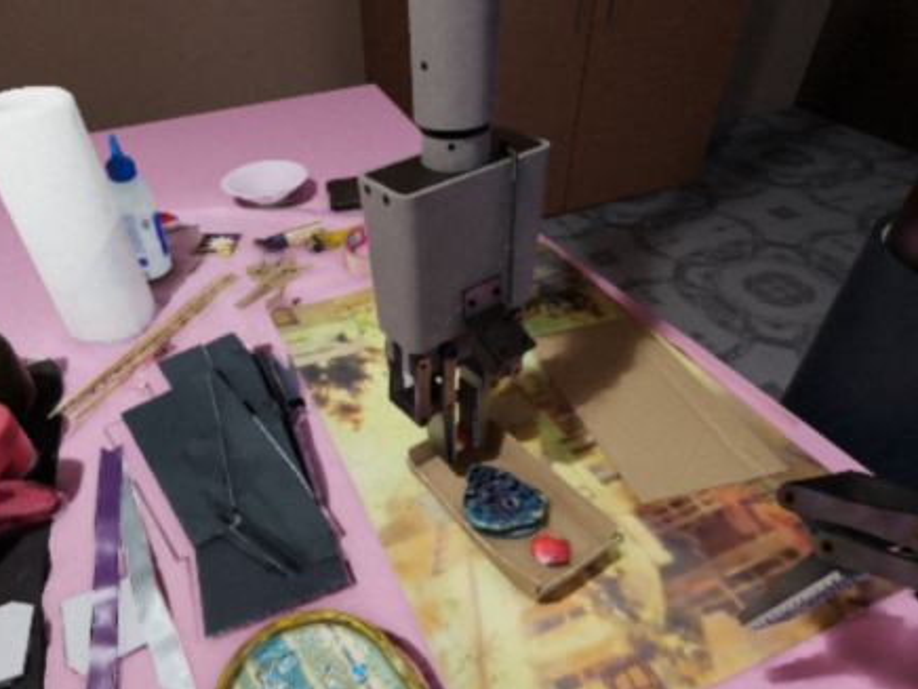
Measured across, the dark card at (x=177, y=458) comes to 5.7 centimetres.
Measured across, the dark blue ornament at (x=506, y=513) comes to 5.6 centimetres.
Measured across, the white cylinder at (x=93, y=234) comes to 8.7 centimetres.
